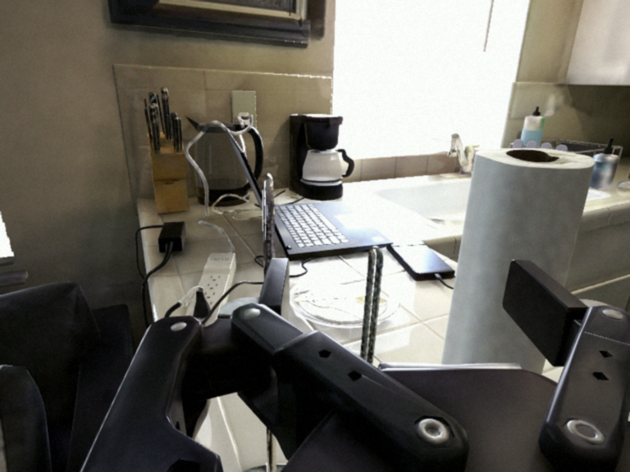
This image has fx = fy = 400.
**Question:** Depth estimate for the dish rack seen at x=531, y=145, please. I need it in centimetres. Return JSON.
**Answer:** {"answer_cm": 158.9}

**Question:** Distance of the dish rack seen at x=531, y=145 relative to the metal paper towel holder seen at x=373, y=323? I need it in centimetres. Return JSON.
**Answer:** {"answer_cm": 162.9}

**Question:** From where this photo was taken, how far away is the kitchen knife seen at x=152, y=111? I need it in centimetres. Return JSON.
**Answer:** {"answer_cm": 88.0}

